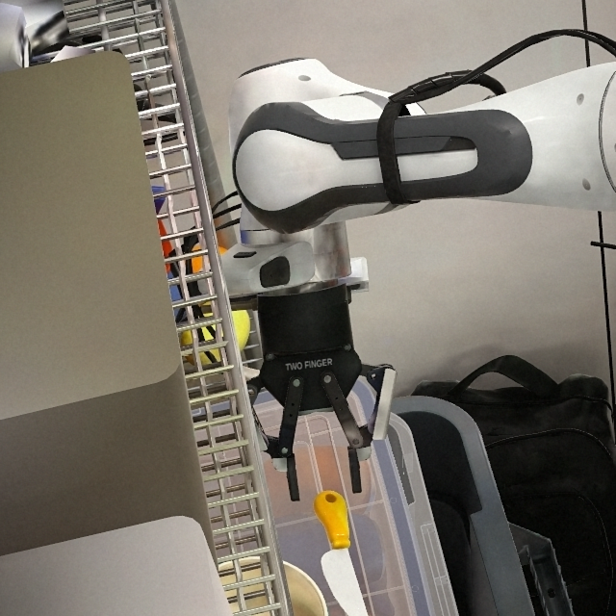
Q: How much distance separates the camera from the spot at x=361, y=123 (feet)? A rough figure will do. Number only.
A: 6
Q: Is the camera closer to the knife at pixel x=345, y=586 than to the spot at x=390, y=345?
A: yes
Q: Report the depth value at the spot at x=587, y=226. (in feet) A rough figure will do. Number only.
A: 9
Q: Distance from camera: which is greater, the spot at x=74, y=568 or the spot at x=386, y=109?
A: spot at x=386, y=109
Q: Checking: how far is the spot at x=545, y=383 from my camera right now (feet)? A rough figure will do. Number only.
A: 10
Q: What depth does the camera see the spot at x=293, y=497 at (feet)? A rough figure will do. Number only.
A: 7
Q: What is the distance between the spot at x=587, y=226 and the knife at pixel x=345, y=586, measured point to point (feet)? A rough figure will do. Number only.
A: 3
